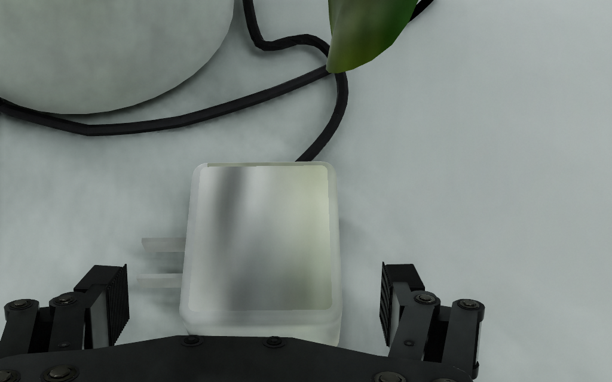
How far should I advance the hand so its fingertips are level with the point at (546, 166)?
1. 6.3 cm
2. 13.0 cm
Answer: 1
Give the straight-line distance between the black cable at (45, 118) and the tool tip.
1. 6.5 cm
2. 21.6 cm
3. 3.6 cm
4. 11.8 cm
Answer: 4
How far sideways must you move the gripper to be aligned with the point at (594, 41)?
1. right 13.6 cm
2. left 13.6 cm
Answer: 1
